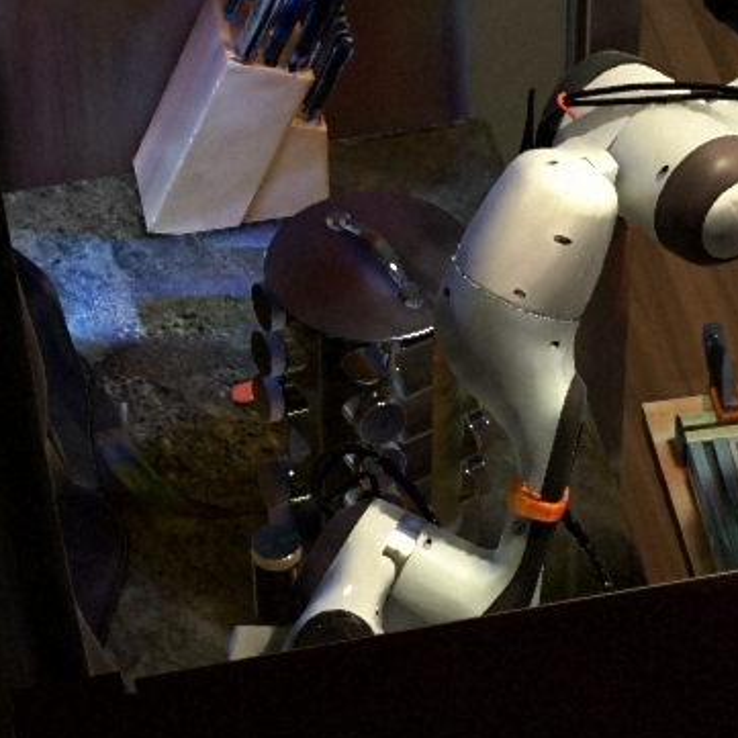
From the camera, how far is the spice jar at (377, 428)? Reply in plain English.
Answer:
It's about 331 cm away.
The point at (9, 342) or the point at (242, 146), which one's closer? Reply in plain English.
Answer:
The point at (9, 342), by the look of it.
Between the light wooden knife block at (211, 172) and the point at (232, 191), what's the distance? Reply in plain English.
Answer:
Approximately 3 cm.
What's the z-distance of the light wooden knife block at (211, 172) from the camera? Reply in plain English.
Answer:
Its depth is about 377 cm.
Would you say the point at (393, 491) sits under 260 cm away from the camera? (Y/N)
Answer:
N
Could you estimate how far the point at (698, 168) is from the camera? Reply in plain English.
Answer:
Estimated at 292 cm.
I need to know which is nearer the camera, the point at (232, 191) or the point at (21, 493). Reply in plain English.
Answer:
Pretty sure it's the point at (21, 493).
